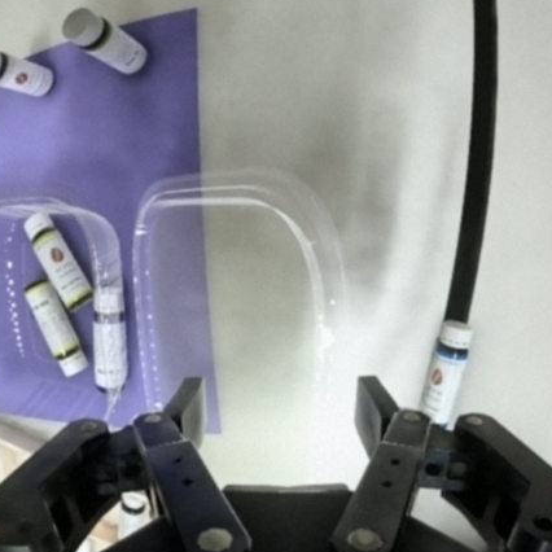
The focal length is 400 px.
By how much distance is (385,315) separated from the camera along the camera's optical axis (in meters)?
0.267

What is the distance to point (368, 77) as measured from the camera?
0.789ft

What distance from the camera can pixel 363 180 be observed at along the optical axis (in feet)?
0.832

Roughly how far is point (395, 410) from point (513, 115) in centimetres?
23.0

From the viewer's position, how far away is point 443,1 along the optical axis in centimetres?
22.2

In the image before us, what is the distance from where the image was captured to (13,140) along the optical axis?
0.276 m

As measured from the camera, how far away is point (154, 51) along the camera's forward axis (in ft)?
0.826

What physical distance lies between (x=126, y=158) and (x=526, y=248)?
29.1cm

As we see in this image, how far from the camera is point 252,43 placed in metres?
0.245

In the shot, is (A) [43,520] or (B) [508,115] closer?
(A) [43,520]

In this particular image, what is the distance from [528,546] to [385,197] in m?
0.225

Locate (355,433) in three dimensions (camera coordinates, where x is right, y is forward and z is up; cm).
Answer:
(6.1, 28.5, -11.9)

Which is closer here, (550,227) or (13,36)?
(550,227)

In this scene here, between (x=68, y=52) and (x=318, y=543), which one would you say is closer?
(x=318, y=543)

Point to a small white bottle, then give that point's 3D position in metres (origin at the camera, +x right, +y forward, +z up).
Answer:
[436, 402], at (0.113, 0.256, -0.086)

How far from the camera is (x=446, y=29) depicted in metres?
0.226

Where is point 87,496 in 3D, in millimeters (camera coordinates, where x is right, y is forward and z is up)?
(-57, 98, -65)

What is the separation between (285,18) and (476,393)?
0.993 feet
